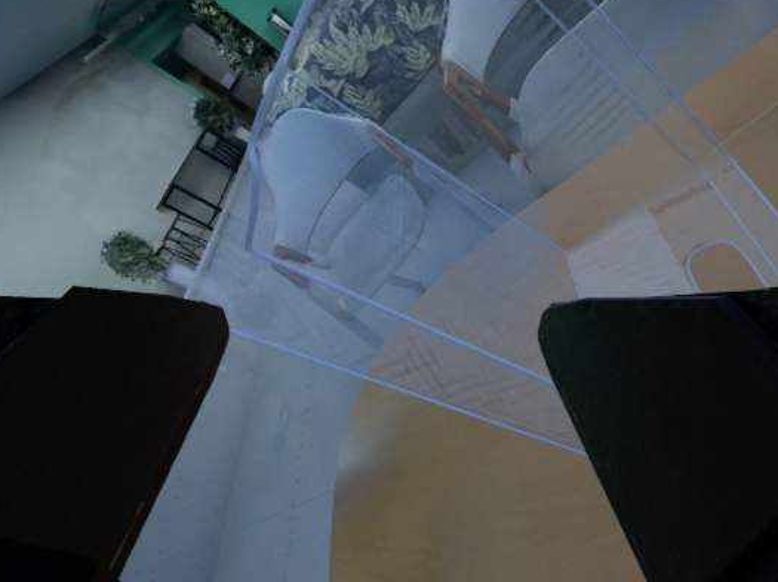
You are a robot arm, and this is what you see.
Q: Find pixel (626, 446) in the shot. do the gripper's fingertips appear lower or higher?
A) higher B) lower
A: A)
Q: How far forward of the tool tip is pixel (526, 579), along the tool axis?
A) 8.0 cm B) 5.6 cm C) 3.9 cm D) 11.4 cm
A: C)
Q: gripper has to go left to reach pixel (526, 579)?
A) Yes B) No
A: B)
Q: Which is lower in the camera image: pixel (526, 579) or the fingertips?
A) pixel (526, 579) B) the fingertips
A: A)
